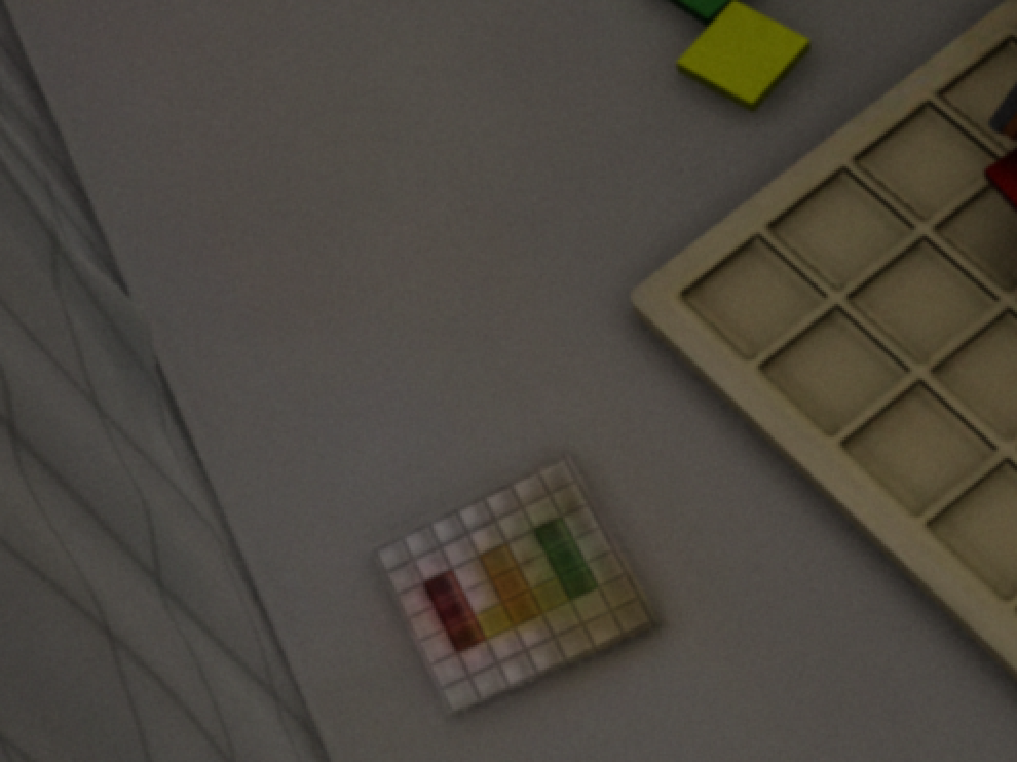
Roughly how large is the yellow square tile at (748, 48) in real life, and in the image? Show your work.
True span ≈ 2.6 cm
Opposite edges: (712, 90), (774, 20)
Span in the image = √((774 - 712)² + (90 - 20)²) = 94 px
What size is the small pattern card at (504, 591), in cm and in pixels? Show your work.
True span ≈ 5.3 cm
Opposite edges: (413, 636), (615, 538)
Span in the image = √((615 - 413)² + (636 - 538)²) = 225 px
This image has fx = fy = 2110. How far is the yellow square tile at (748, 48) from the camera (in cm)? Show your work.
Depth = focal length × true span / span in the image = 2110 × 2.6 / 94 = 58.4 cm
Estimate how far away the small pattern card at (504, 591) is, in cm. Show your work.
Depth = focal length × true span / span in the image = 2110 × 5.3 / 225 = 49.7 cm
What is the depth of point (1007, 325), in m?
0.50
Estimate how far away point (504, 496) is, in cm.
50.6
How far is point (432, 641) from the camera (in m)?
0.49
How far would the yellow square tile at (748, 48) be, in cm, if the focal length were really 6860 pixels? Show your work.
Depth = focal length × true span / span in the image = 6860 × 2.6 / 94 = 189.7 cm
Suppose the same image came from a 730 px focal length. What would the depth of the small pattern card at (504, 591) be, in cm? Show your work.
Depth = focal length × true span / span in the image = 730 × 5.3 / 225 = 17.2 cm
